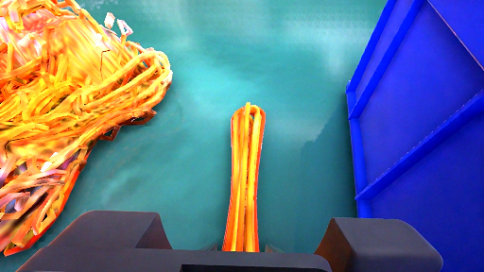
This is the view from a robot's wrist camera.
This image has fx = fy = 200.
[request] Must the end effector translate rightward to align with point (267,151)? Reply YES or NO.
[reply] YES
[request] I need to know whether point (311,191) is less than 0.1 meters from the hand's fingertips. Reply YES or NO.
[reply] YES
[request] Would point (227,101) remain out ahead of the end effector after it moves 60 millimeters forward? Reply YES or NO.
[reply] YES
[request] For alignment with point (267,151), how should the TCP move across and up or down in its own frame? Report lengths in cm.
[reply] 2.5 centimeters to the right, then 4.3 centimeters up
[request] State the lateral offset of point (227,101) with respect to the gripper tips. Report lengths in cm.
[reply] 1.9 centimeters to the left
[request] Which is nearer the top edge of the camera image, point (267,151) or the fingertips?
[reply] point (267,151)
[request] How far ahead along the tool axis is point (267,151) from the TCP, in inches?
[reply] approximately 3.0 inches
